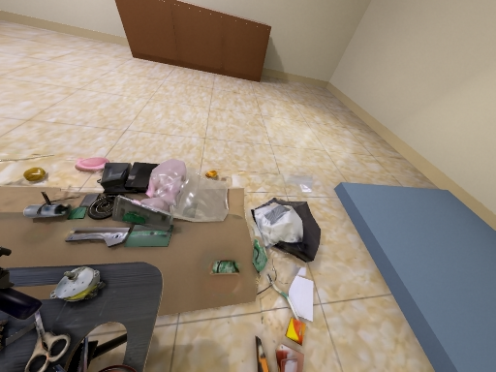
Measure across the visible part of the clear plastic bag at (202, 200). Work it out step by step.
True size ~ 24.1 cm
Endpoints: (180, 191), (228, 211)
Size in pixels = sqrt((228 - 180)**2 + (211 - 191)**2) = 52 px
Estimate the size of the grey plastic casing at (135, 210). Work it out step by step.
True size ~ 23.8 cm
Endpoints: (113, 206), (173, 218)
Size in pixels = sqrt((173 - 113)**2 + (218 - 206)**2) = 61 px
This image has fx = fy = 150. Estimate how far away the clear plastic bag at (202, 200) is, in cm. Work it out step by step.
Distance from the camera = focal length * true size / size in pixels = 150 * 24.1 / 52 = 69.5 cm
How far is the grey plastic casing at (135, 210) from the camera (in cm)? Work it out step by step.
Distance from the camera = focal length * true size / size in pixels = 150 * 23.8 / 61 = 58.5 cm
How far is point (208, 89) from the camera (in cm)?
159.3
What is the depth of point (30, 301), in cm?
19.3
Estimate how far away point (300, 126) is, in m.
1.44
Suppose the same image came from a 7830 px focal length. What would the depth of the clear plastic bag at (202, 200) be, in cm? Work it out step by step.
Distance from the camera = focal length * true size / size in pixels = 7830 * 24.1 / 52 = 3628.9 cm
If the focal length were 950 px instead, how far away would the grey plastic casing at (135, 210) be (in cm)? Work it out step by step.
Distance from the camera = focal length * true size / size in pixels = 950 * 23.8 / 61 = 370.7 cm
